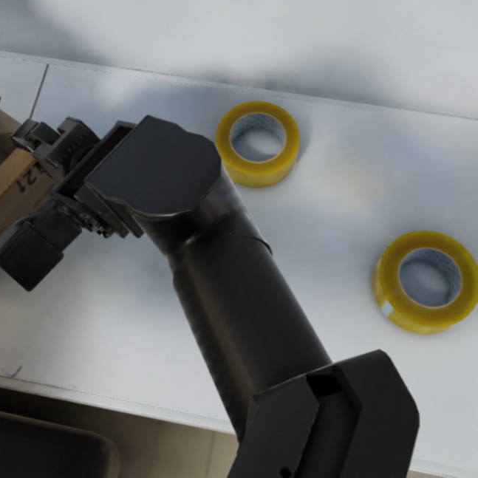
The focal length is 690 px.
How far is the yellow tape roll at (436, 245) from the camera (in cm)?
89.6
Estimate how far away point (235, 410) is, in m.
0.411
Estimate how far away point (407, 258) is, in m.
0.918
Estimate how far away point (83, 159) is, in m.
0.635
